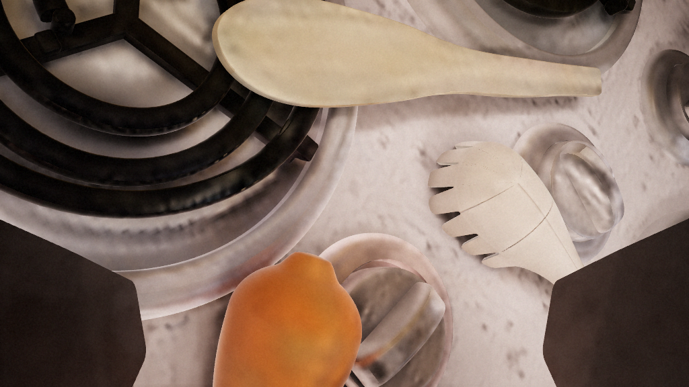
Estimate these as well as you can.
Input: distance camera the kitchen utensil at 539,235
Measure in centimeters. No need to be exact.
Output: 19 centimeters.
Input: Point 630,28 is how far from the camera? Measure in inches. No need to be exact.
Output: 10 inches.
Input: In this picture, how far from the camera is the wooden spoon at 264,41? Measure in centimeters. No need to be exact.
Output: 15 centimeters.
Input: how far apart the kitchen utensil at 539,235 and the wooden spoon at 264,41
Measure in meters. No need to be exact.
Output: 0.10 meters.
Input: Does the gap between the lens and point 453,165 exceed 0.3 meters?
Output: No.
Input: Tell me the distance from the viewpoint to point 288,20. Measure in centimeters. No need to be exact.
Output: 15 centimeters.
